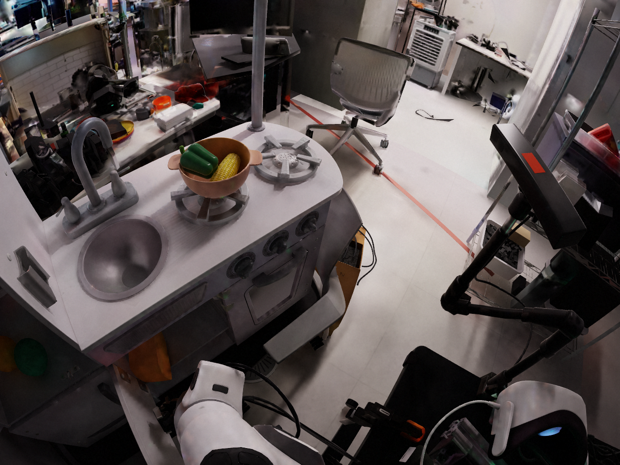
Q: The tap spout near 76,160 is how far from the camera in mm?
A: 374
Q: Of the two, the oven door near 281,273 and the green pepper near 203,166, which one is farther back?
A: oven door
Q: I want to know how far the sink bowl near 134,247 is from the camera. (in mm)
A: 491
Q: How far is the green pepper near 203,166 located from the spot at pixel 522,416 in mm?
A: 586
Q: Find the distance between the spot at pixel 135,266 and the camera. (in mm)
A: 485
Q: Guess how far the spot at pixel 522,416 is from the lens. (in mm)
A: 290
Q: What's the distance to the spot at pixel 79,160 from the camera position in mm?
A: 377
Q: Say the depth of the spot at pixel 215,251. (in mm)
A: 453
